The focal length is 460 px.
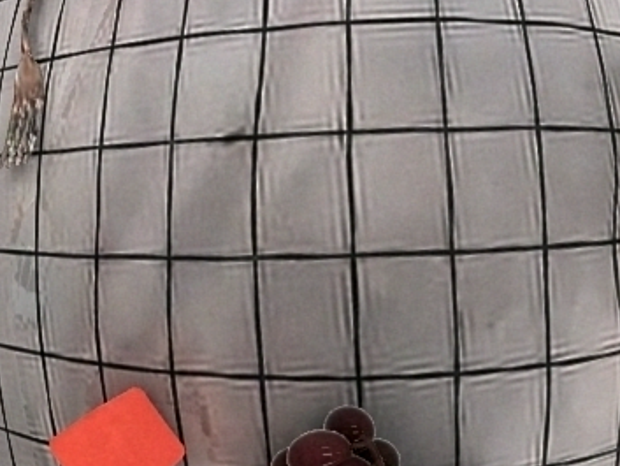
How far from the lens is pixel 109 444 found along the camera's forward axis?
0.148 meters

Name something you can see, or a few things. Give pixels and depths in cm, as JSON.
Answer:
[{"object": "fork", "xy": [28, 81], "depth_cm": 19.6}, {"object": "coral-red cube", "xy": [132, 465], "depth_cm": 14.7}]

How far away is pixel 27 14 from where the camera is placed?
0.188m

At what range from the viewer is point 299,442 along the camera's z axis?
145 millimetres

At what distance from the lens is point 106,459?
0.486ft

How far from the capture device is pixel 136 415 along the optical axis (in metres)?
0.166

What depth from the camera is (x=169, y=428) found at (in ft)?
0.591

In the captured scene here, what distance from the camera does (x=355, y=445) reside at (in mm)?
142
